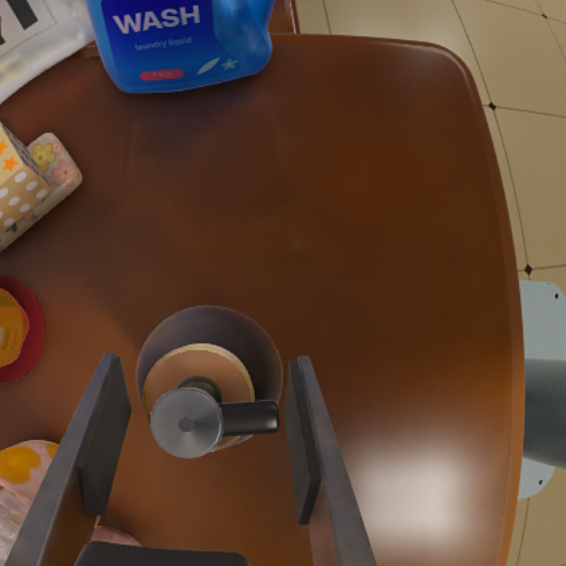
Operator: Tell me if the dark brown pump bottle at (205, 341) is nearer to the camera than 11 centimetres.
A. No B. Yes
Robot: A
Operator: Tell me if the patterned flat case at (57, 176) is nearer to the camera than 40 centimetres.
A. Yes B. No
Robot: A
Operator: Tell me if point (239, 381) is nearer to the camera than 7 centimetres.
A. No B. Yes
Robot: A
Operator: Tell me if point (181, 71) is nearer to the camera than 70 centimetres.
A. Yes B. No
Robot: A
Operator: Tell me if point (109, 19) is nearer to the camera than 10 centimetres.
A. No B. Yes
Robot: A
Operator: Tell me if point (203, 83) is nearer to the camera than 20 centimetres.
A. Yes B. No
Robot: B
